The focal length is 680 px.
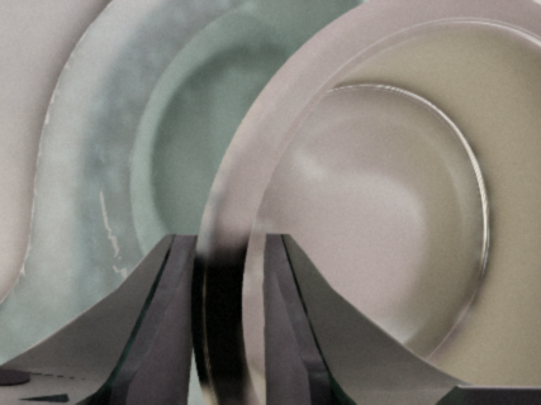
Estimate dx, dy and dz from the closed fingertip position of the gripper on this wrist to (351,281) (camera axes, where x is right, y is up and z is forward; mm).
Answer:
(31, -19, 55)

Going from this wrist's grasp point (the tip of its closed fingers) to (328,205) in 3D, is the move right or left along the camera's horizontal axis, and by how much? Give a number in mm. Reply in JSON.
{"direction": "right", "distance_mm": 24}

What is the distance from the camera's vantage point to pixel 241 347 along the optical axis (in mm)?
133

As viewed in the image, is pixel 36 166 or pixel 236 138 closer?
pixel 236 138

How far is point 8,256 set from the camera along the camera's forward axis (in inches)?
9.43

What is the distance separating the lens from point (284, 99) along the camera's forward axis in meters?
0.130

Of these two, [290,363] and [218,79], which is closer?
[290,363]

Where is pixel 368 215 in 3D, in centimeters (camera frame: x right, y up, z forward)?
(2.8, -0.4, 19.2)

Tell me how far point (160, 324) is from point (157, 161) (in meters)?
0.157

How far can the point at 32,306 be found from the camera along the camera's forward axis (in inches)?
8.82

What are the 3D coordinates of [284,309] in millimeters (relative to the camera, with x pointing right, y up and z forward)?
(2, -16, 101)

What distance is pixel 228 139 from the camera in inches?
10.07

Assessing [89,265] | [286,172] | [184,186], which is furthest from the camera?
[184,186]

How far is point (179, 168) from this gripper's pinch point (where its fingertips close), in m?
0.116

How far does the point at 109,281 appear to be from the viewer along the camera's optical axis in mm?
204

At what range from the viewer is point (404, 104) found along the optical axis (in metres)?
0.195

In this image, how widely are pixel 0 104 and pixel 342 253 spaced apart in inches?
5.03

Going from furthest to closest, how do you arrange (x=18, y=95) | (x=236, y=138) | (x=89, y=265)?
1. (x=18, y=95)
2. (x=89, y=265)
3. (x=236, y=138)

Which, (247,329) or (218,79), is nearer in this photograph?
(247,329)

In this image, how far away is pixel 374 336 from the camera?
0.088 metres

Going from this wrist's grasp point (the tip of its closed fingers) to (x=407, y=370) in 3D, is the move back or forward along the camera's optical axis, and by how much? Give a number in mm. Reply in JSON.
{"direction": "back", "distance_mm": 62}

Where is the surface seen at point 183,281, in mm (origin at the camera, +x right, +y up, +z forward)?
(-15, -14, 117)

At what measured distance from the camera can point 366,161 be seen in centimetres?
19.0

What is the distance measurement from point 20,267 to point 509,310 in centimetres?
16.6

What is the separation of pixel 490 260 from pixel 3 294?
0.167m

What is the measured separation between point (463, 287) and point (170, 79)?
115 millimetres

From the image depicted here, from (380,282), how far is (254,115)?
0.285 ft
